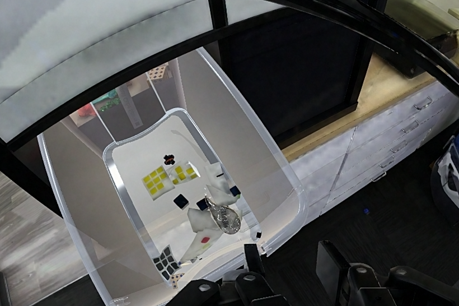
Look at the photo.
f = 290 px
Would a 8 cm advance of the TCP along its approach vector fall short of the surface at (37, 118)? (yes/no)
yes
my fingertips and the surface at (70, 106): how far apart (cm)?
33
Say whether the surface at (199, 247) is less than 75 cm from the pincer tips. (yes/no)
yes
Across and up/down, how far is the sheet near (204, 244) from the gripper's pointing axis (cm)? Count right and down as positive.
(-8, 15)
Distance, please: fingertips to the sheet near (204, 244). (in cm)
42
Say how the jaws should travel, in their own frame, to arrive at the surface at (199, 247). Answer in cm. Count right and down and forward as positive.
(-9, 16, 38)
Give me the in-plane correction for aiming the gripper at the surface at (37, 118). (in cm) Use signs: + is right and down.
(-29, -10)
